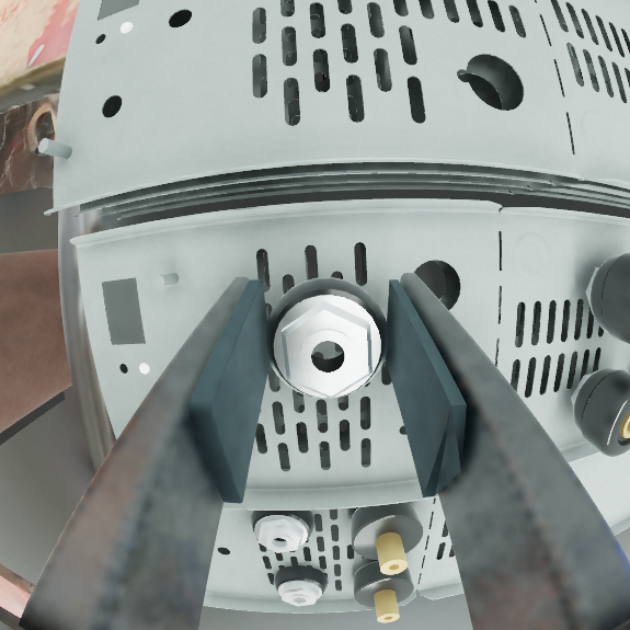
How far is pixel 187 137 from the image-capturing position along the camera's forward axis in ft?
0.231

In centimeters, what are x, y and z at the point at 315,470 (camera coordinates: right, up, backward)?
(0.0, -5.8, -11.7)

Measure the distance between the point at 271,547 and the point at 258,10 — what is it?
7.95 inches

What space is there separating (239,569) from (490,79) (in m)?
0.246

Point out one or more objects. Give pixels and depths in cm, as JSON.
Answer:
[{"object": "dark grey disc", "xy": [374, 593], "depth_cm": 13.1}, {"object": "black cylinder", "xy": [605, 400], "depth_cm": 8.5}]

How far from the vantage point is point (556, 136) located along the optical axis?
67 mm

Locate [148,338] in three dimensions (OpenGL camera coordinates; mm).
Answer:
(-58, -8, -108)

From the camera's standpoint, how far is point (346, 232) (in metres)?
0.100

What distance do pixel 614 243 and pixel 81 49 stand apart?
202 millimetres

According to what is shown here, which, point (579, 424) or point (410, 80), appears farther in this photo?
point (579, 424)

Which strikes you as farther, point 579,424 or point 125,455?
point 579,424

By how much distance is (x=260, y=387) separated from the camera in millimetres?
68

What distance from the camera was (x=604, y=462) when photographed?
13.4 cm

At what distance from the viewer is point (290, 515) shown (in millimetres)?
128

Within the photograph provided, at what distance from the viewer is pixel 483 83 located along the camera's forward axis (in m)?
0.088

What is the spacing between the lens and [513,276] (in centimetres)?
10.1

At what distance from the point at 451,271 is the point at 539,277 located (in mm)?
33
